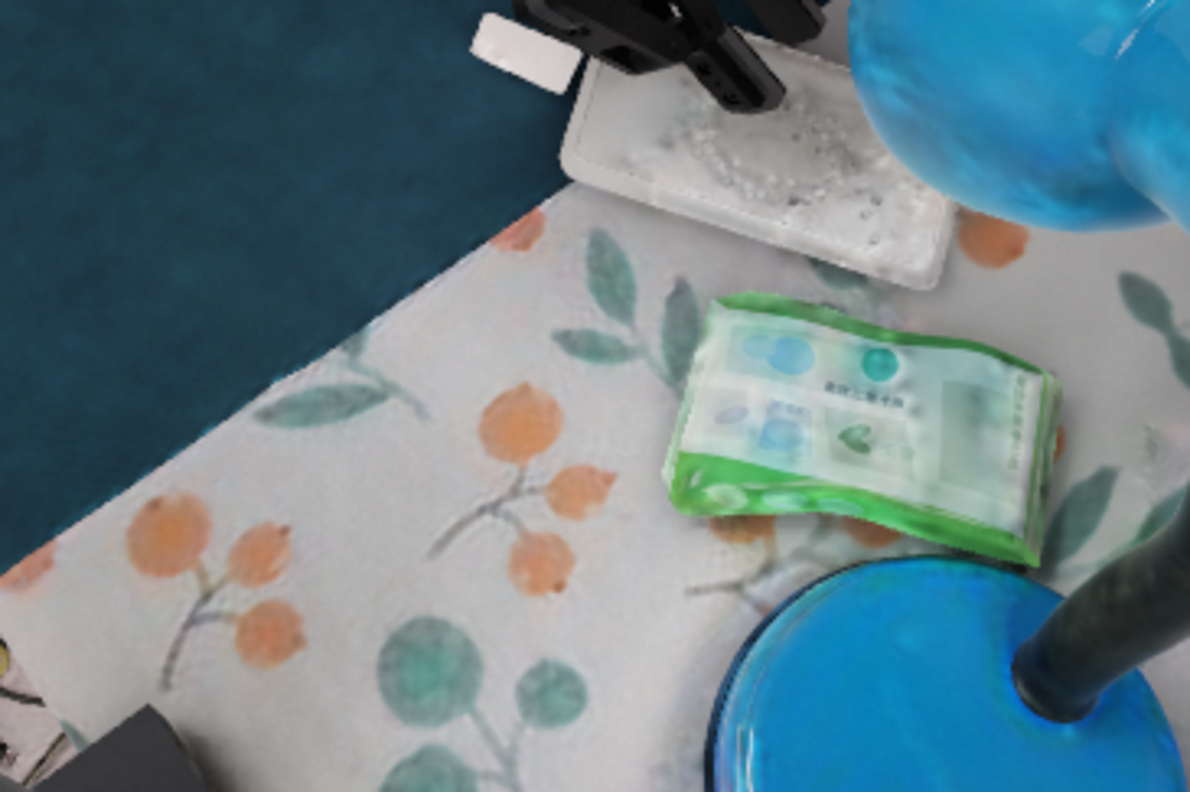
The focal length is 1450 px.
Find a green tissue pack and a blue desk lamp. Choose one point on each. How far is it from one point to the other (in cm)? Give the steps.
Green tissue pack: at (810, 382), depth ≈ 49.0 cm
Blue desk lamp: at (1090, 47), depth ≈ 29.3 cm
Gap in the image plane ≈ 8.3 cm
Depth gap = 49.0 - 29.3 = 19.7 cm
Total distance = √(gap in the image plane² + depth gap²) = √(8.3² + 19.7²) = 21.4 cm
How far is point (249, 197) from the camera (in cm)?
55.4
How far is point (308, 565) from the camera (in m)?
0.485
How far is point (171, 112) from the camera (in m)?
0.572
